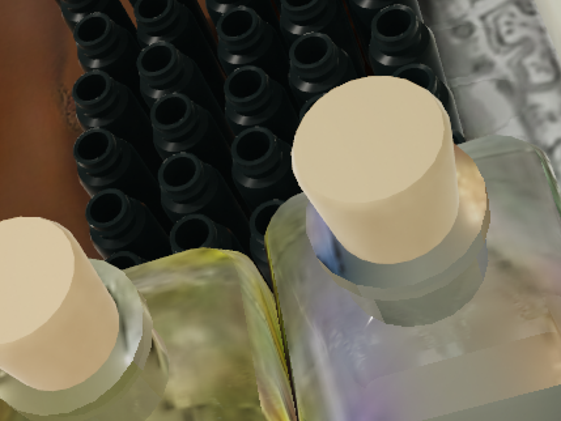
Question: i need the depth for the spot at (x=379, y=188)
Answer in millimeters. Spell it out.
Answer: Two hundred three millimetres.

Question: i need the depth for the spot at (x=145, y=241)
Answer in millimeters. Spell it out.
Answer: Three hundred thirty-six millimetres.

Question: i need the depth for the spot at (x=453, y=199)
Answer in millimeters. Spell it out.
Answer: Two hundred seventeen millimetres.

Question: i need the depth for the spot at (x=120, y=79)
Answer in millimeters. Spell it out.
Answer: Three hundred seventy-six millimetres.

